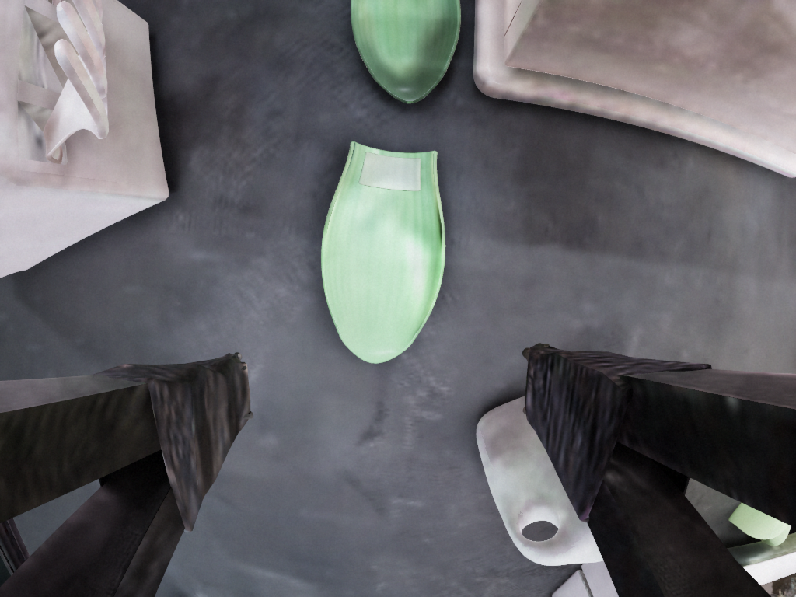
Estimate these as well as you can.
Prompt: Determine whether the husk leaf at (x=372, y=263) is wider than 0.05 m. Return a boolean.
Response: false

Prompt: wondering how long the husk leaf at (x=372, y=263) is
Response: 0.065 m

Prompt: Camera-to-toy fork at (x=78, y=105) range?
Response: 0.050 m

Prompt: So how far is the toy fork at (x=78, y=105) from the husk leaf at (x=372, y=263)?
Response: 0.090 m

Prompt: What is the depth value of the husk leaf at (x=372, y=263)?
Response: 0.123 m

